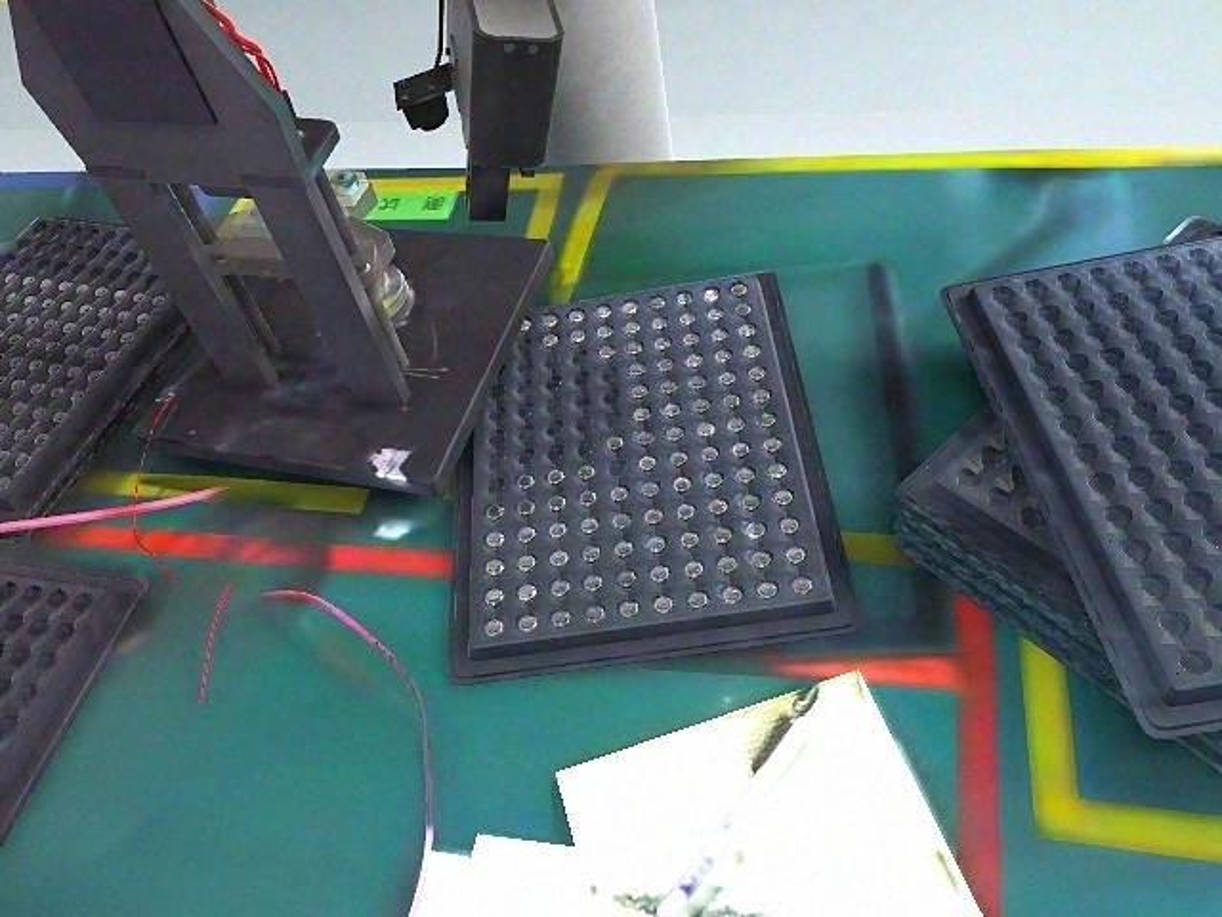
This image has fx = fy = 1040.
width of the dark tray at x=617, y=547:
219 mm
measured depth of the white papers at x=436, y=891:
483 mm
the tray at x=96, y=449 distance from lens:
705 mm
